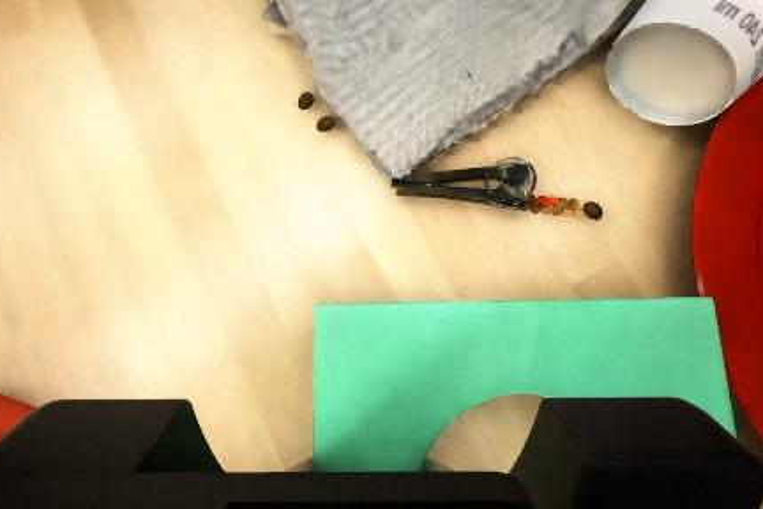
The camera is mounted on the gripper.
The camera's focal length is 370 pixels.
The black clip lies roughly 134 mm from the fingertips.
